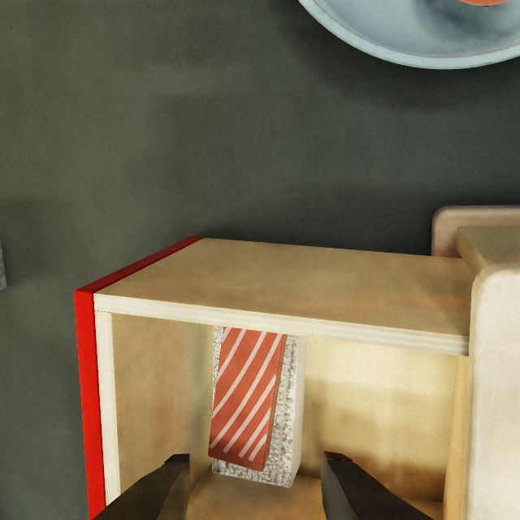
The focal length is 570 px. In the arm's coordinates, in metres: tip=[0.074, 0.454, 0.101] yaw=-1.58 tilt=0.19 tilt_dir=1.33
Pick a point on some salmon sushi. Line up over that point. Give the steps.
Salmon sushi: at (255, 409)
Spot straight below the gripper: (291, 365)
Error right in the image: about -0.013 m
Error up in the image: about -0.015 m
Image right, in the arm's axes = (cos(yaw), sin(yaw)) = (cos(-1.58), sin(-1.58)) = (-0.009, -1.000)
Image up, in the arm's axes = (-sin(yaw), cos(yaw)) = (1.000, -0.009)
Move = error right * image right + error up * image up = -0.013 * (-0.009, -1.000) + (-0.015) * (1.000, -0.009) = (-0.015, 0.013) m
Goal = tip + move = (0.074, 0.454) + (-0.015, 0.013) = (0.059, 0.467) m
Length of the move = sqrt((-0.015)^2 + 0.013^2) = 0.01985 m
Lined up already (within 0.02 m)? 0.01985 < 0.02, so yes
